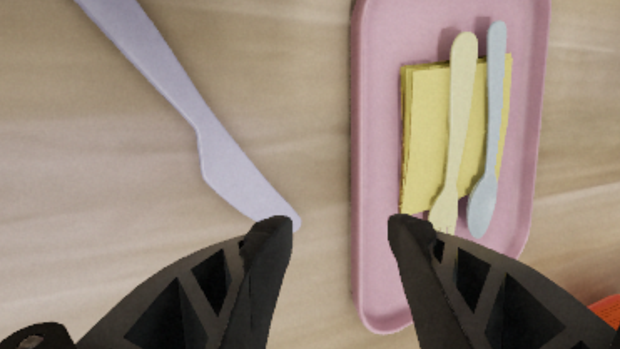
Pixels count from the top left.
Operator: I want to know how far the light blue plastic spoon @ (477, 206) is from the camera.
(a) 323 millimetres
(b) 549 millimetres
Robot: (a) 323 millimetres
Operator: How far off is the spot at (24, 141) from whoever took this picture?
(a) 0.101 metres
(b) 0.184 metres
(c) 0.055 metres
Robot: (b) 0.184 metres
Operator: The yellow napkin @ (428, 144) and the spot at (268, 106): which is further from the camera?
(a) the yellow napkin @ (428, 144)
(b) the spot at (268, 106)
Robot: (a) the yellow napkin @ (428, 144)
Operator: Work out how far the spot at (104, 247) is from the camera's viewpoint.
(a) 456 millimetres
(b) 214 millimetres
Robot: (b) 214 millimetres
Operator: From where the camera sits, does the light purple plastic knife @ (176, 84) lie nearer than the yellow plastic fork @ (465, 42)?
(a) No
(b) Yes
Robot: (b) Yes
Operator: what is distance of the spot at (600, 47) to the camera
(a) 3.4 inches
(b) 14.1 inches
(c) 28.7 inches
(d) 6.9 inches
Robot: (b) 14.1 inches
